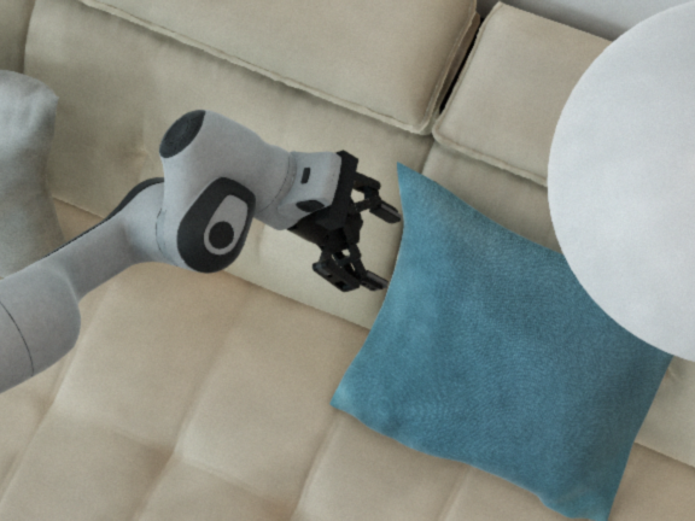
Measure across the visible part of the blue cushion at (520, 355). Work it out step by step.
Real size ≈ 38.9 cm
Endpoints: (385, 296), (647, 412)
Size in the image = √((647 - 385)² + (412 - 296)²) = 287 px
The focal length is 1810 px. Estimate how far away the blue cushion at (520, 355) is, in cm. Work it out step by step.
Depth = focal length · real size / size in the image = 1810 · 38.9 / 287 = 245.3 cm
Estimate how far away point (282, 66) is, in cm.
238.5
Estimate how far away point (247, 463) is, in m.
2.588
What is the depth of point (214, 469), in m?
2.589
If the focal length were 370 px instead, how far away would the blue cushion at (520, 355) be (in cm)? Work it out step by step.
Depth = focal length · real size / size in the image = 370 · 38.9 / 287 = 50.1 cm
